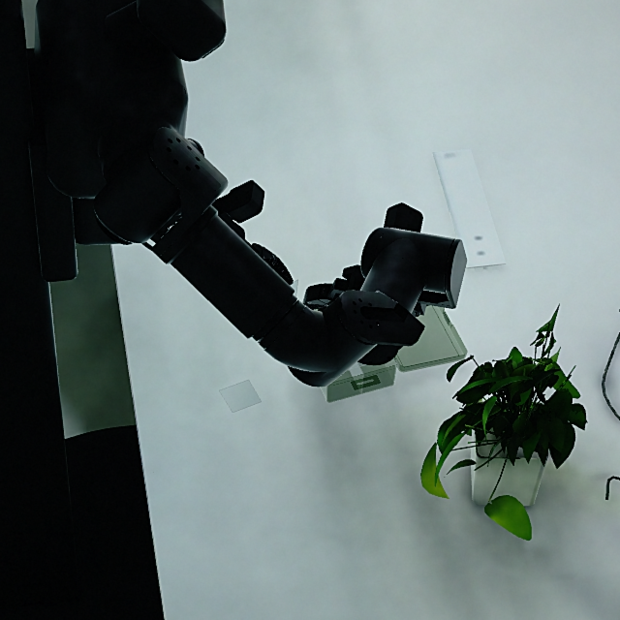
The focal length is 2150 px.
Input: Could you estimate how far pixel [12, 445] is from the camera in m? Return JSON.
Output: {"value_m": 3.25}
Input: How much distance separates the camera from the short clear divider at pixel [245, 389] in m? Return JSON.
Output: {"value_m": 3.29}
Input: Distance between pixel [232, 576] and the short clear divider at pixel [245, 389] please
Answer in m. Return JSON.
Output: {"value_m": 0.34}
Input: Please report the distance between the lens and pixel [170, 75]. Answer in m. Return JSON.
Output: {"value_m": 2.71}
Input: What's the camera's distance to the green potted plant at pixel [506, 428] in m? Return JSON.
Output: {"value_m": 3.08}
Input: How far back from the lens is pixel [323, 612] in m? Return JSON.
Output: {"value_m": 3.04}
